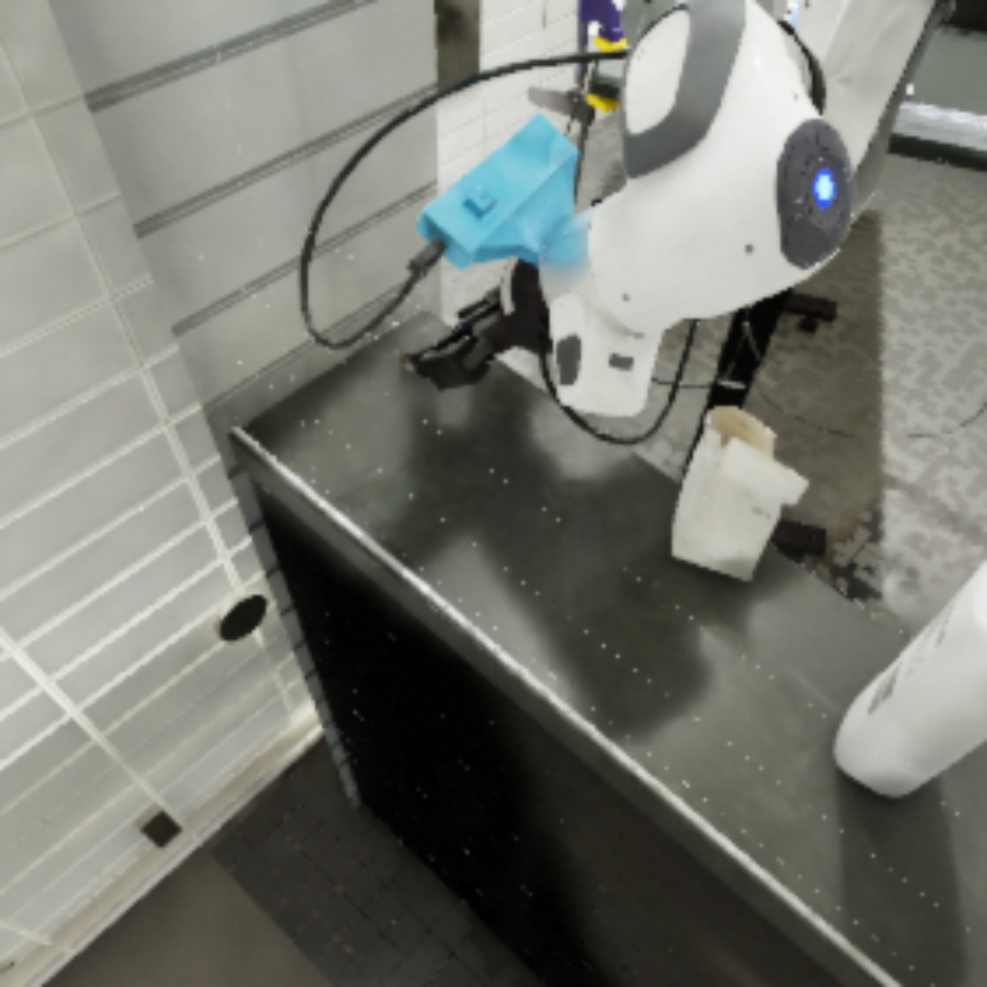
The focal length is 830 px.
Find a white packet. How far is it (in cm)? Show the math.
Pixel: (729, 544)
Opposite edges: (686, 474), (780, 509)
Apparent size = √((780 - 686)² + (509 - 474)²) = 100 px
Physical size ≈ 6.8 cm
Distance from the camera = focal length · physical size / apparent size = 830 · 6.8 / 100 = 56.4 cm
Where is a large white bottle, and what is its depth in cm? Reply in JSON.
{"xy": [967, 687], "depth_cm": 41.2}
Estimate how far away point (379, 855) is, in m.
1.363
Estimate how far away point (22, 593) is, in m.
0.784
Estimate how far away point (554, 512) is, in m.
0.632
